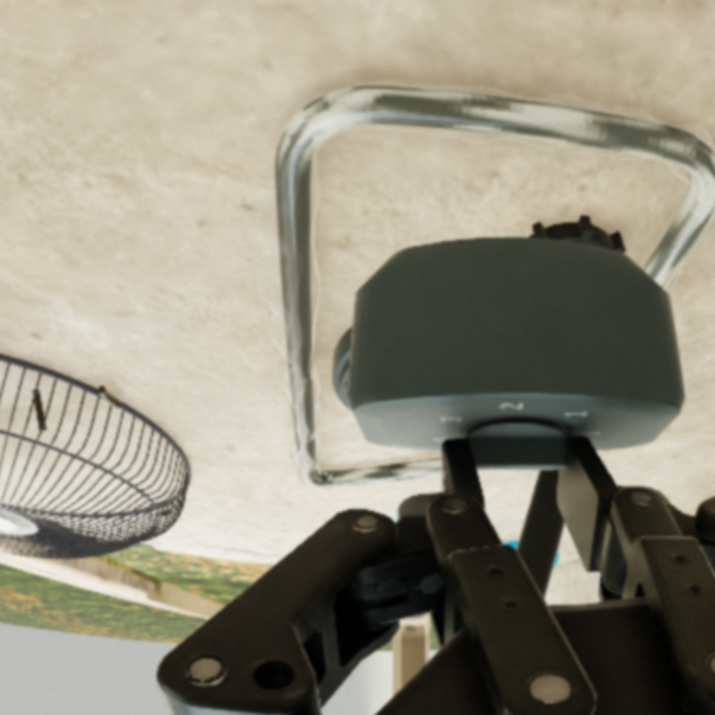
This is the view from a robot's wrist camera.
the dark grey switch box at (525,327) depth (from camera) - 15 centimetres
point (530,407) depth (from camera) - 14 centimetres
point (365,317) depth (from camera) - 16 centimetres
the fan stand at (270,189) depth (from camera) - 21 centimetres
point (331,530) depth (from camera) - 12 centimetres
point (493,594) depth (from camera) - 9 centimetres
